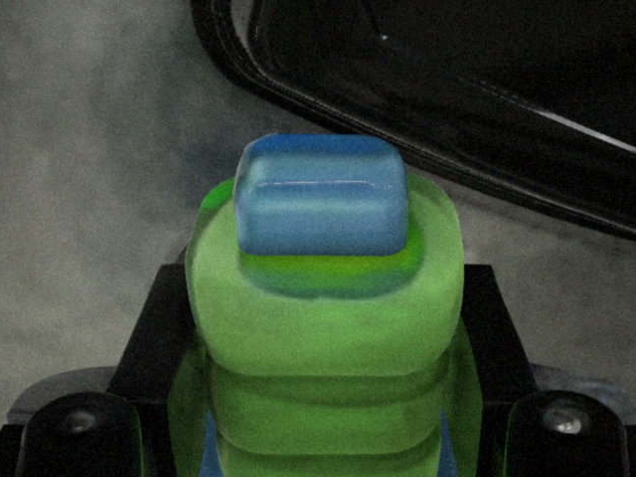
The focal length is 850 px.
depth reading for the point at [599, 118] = 241 millimetres.
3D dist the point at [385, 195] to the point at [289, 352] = 24 millimetres.
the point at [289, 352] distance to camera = 107 millimetres.
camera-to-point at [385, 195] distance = 98 millimetres.
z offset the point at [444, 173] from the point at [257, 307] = 187 millimetres.
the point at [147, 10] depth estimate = 257 millimetres.
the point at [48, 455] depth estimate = 83 millimetres.
